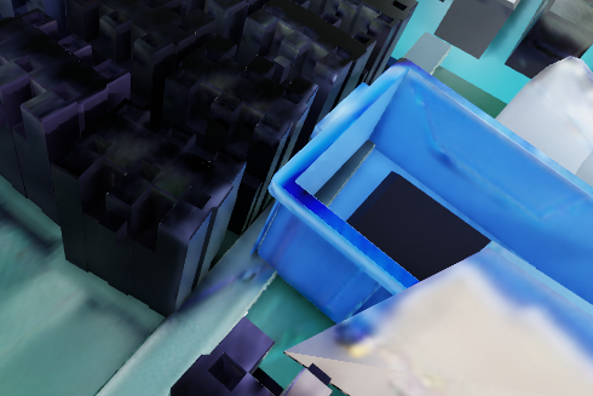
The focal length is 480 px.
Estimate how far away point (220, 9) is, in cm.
45.9
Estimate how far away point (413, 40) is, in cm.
81.6
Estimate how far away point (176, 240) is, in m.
0.31
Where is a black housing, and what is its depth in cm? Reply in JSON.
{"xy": [132, 227], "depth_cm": 32.5}
